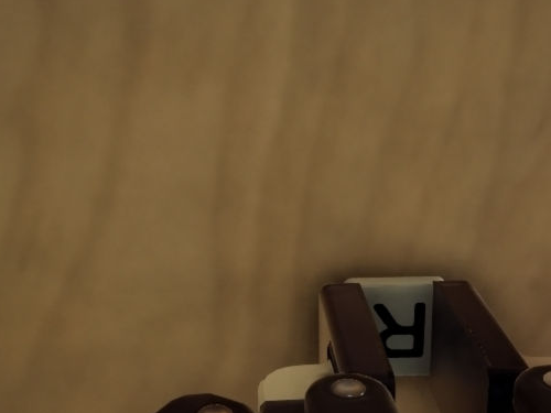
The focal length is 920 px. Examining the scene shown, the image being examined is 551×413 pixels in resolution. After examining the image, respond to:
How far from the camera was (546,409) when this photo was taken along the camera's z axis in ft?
0.390

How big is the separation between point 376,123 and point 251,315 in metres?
0.042

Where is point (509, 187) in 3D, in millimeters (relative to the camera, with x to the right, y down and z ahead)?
(42, -3, 166)

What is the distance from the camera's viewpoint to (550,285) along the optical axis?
0.567 feet

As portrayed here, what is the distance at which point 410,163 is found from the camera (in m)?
0.164

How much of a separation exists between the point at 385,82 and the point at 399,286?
37 millimetres

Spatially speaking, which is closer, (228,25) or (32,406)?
(228,25)

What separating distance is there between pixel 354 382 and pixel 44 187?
6.9cm

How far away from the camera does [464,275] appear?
17.1 cm

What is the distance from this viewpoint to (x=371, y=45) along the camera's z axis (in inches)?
6.17

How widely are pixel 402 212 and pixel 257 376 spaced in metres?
0.042

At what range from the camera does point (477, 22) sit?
0.157 m

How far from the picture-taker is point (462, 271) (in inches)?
6.73

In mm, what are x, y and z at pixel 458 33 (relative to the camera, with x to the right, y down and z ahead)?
(31, -29, 157)

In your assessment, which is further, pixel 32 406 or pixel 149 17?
pixel 32 406

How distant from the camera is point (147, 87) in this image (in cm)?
15.7

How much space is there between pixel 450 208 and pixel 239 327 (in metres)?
0.044

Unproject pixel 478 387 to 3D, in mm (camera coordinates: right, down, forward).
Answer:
(30, 27, 139)

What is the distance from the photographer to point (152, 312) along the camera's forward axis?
17.0cm

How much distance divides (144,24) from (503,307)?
0.274 ft
